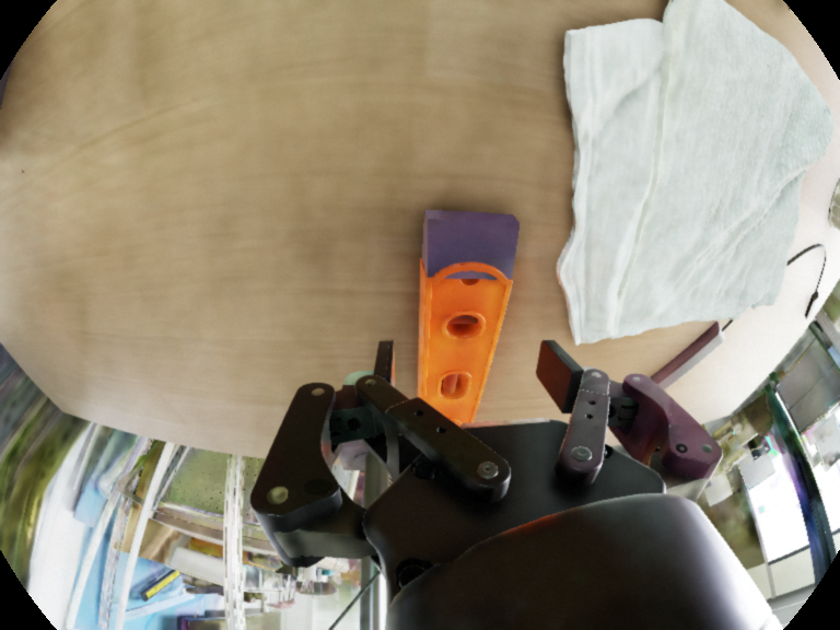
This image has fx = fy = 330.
For the fingertips to be even with point x=44, y=317, the arm must advance 2.8 cm.
For the fingers to line up with the long thin dark bar located at x=709, y=338, the hand should shift 23.7 cm right.
Between point x=467, y=322 and point x=681, y=391, my fingertips are closest to point x=467, y=322.
